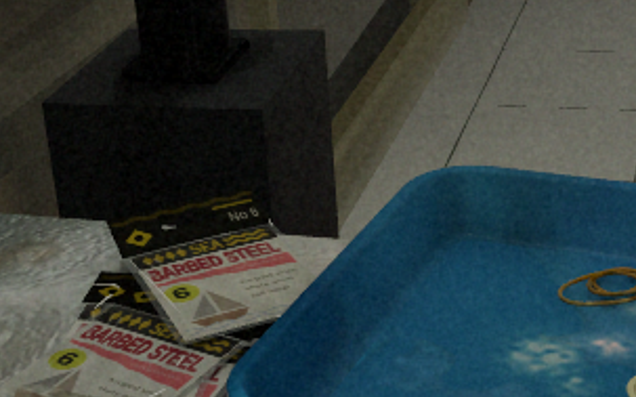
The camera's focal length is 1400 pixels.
[INFO] excess range of point x=133, y=192 relative to the rubber band at x=599, y=290: 28 centimeters
[INFO] less depth (point x=276, y=76 vs point x=194, y=391): Point x=194, y=391
[INFO] which farther point x=238, y=137 or point x=624, y=259: Point x=238, y=137
[INFO] d(the rubber band at x=599, y=290, point x=194, y=391): 17 centimeters
[INFO] point x=481, y=267 z-depth: 60 centimeters
